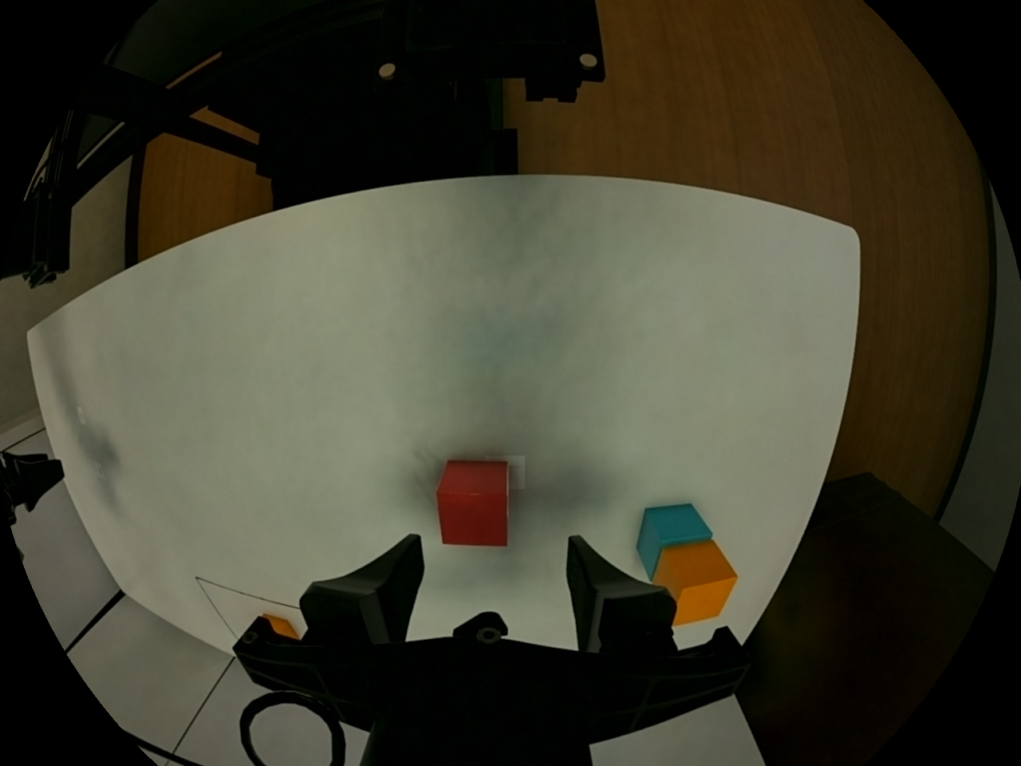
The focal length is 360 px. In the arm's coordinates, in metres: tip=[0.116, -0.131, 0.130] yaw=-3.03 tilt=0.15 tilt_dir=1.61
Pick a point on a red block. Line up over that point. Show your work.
Red block: pixel (474, 523)
Spot straight below the gripper: (496, 512)
Offset right in the picture ≈ -0.013 m
Offset up in the picture ≈ -0.009 m
Picture right, in the arm's axes = (cos(yaw), sin(yaw)) = (cos(-3.03), sin(-3.03)) = (-0.994, -0.111)
Picture up, in the arm's axes = (-sin(yaw), cos(yaw)) = (0.111, -0.994)
Move = offset right · picture right + offset up · picture up = -0.013 · (-0.994, -0.111) + (-0.009) · (0.111, -0.994) = (0.012, 0.010) m
New position = tip + move = (0.116, -0.131) + (0.012, 0.010) = (0.128, -0.121) m
Length of the move = √(0.012² + 0.010²) = 0.016 m
Lined up to begin with (within 0.02 m)? 0.016 < 0.02, so yes
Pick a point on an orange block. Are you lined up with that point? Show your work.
Orange block: pixel (699, 571)
Spot straight below the gripper: (496, 512)
Offset right in the picture ≈ 0.124 m
Offset up in the picture ≈ -0.035 m
Picture right, in the arm's axes = (cos(yaw), sin(yaw)) = (cos(-3.03), sin(-3.03)) = (-0.994, -0.111)
Picture up, in the arm's axes = (-sin(yaw), cos(yaw)) = (0.111, -0.994)
Move = offset right · picture right + offset up · picture up = 0.124 · (-0.994, -0.111) + (-0.035) · (0.111, -0.994) = (-0.127, 0.021) m
New position = tip + move = (0.116, -0.131) + (-0.127, 0.021) = (-0.011, -0.110) m
Length of the move = √((-0.127)² + 0.021²) = 0.129 m
Lined up (within 0.02 m)? 0.129 ≥ 0.02, so no
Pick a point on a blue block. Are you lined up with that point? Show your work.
Blue block: pixel (685, 519)
Spot straight below the gripper: (496, 512)
Offset right in the picture ≈ 0.132 m
Offset up in the picture ≈ -0.030 m
Picture right, in the arm's axes = (cos(yaw), sin(yaw)) = (cos(-3.03), sin(-3.03)) = (-0.994, -0.111)
Picture up, in the arm's axes = (-sin(yaw), cos(yaw)) = (0.111, -0.994)
Move = offset right · picture right + offset up · picture up = 0.132 · (-0.994, -0.111) + (-0.030) · (0.111, -0.994) = (-0.135, 0.015) m
New position = tip + move = (0.116, -0.131) + (-0.135, 0.015) = (-0.019, -0.116) m
Length of the move = √((-0.135)² + 0.015²) = 0.136 m
Lined up (within 0.02 m)? 0.136 ≥ 0.02, so no
